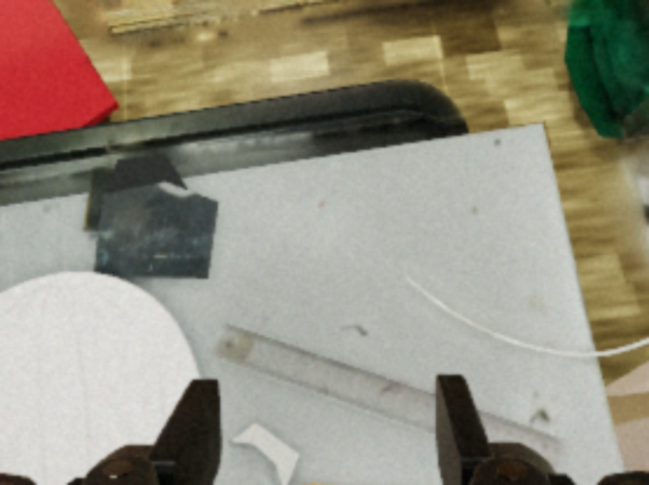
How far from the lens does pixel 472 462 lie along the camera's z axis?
0.403ft

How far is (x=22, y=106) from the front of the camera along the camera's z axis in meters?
1.045

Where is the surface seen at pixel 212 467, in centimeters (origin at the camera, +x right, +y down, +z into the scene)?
(-2.5, 4.9, 15.7)

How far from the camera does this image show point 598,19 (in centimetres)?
104.0

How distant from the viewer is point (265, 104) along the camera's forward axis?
2.218ft

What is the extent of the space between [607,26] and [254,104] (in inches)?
26.62

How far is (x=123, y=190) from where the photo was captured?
0.633 m

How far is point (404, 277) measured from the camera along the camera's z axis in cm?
60.5

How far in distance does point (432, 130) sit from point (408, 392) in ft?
0.898

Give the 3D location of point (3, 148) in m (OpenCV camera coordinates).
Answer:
(-0.344, -0.106, 0.690)

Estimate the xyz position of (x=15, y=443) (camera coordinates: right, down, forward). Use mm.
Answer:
(-264, 166, 588)

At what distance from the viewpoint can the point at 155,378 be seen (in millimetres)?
595

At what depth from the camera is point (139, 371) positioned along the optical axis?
23.47 inches

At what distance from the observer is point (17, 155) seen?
0.687 metres
